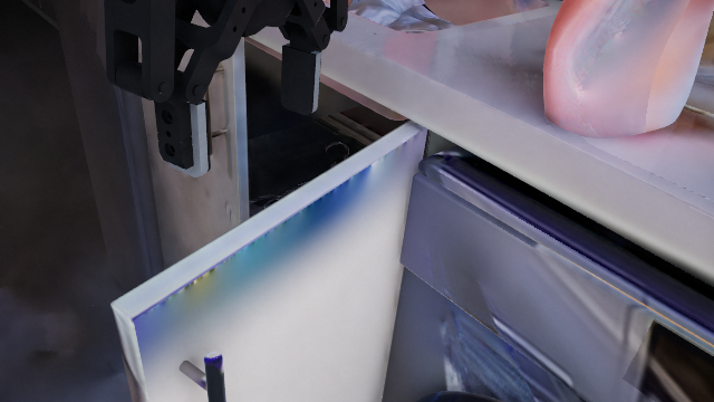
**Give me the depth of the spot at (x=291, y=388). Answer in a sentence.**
Judging by eye, the spot at (x=291, y=388) is 51.4 cm from the camera.

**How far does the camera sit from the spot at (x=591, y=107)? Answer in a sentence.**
The z-distance from the camera to the spot at (x=591, y=107) is 42.3 cm.

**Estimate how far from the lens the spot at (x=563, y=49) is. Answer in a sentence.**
Measured from the camera, the spot at (x=563, y=49) is 40.0 cm away.

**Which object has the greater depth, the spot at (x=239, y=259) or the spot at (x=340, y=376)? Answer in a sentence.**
From the camera's viewpoint, the farther of the spot at (x=239, y=259) and the spot at (x=340, y=376) is the spot at (x=340, y=376).

